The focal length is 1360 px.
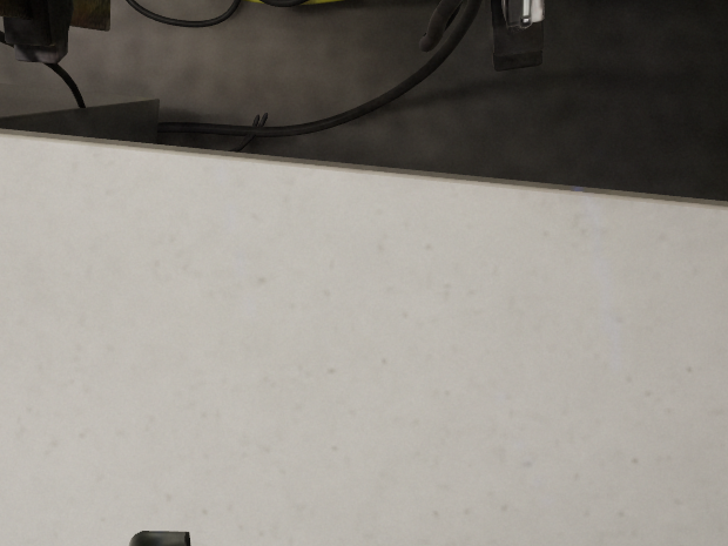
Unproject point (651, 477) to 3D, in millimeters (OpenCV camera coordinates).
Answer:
(113, 81, 553)

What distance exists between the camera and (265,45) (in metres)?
1.390

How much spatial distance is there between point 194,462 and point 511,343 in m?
0.139

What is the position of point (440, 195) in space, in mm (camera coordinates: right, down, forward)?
(30, -31, 540)

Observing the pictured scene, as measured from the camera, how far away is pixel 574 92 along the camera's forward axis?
138.4 cm

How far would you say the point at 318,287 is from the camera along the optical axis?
0.548 metres

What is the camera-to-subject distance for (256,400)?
55.6 cm

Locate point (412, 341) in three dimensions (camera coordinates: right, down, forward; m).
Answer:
(0.019, 0.027, 0.549)

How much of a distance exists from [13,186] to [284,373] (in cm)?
13.6

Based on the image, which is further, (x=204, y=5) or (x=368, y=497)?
(x=204, y=5)

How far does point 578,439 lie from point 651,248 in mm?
81

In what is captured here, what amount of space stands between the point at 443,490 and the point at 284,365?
3.21 inches

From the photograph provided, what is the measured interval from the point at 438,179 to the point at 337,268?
5.4cm

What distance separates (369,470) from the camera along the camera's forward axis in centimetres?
55.8

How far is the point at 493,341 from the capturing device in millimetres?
548

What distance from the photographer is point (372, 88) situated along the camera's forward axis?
1392mm

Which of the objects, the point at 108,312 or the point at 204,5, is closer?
the point at 108,312

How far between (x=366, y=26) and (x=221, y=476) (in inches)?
35.01

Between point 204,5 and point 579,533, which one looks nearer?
point 579,533

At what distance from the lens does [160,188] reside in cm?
54.5

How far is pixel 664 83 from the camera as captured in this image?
138.0 centimetres
